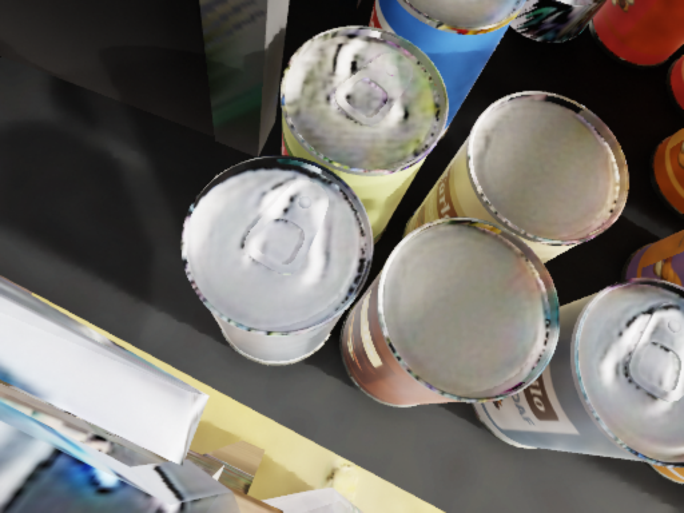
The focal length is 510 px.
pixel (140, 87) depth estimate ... 8.9 inches
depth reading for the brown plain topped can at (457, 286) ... 5.8 inches
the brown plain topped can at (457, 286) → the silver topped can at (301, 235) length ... 1.9 inches
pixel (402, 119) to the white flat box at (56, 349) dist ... 4.7 inches
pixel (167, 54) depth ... 7.7 inches
